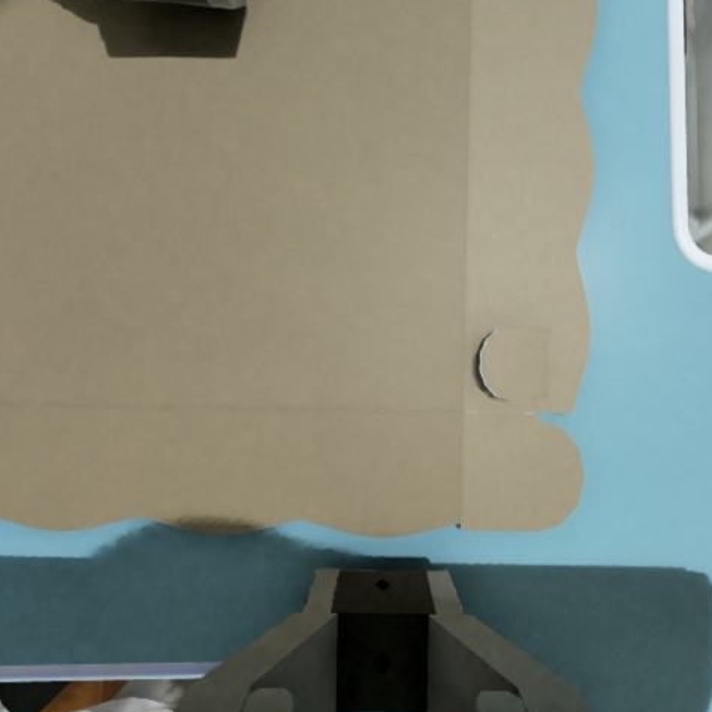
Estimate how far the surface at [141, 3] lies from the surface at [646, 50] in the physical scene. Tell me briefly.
Estimated: 122 millimetres.
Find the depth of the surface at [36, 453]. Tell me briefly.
Somewhere near 93 millimetres.
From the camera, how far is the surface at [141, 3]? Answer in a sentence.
It's 96 millimetres away.
